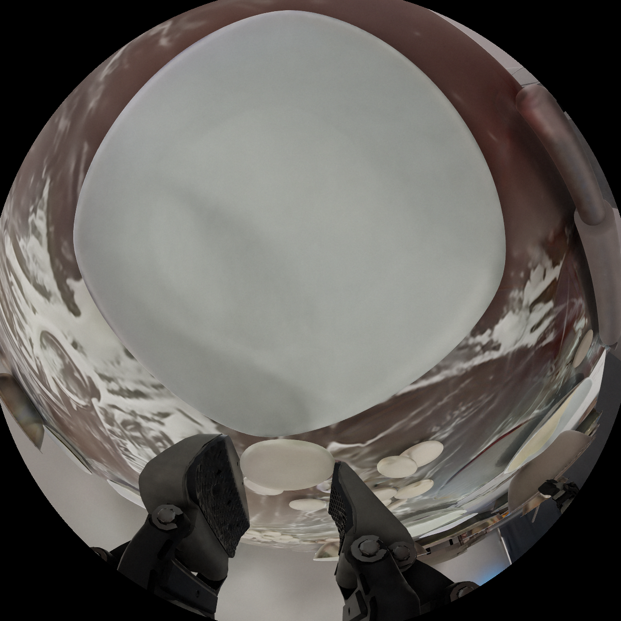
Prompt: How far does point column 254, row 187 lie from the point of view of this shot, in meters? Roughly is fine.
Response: about 0.07 m

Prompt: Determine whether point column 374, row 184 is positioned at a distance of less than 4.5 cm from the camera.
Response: no

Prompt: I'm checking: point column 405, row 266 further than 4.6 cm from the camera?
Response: yes

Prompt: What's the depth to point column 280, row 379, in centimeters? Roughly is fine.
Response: about 10 cm

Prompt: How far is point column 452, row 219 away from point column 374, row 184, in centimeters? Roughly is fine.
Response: about 3 cm

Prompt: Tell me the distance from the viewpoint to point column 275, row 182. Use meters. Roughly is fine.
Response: about 0.07 m

